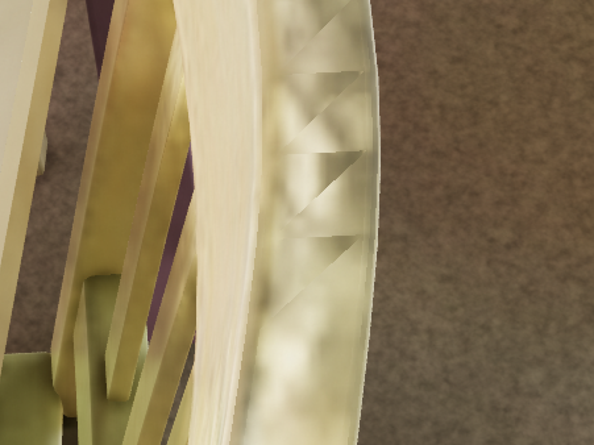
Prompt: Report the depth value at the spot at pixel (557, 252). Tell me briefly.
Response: 1.80 m or so.

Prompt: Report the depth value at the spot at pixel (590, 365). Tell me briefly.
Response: 1.74 m or so.

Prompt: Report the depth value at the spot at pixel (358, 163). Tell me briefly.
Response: 0.74 m or so.

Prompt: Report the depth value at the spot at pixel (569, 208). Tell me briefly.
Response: 1.82 m or so.

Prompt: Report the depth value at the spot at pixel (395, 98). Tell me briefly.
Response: 1.89 m or so.

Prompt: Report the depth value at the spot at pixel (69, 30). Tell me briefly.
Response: 1.94 m or so.

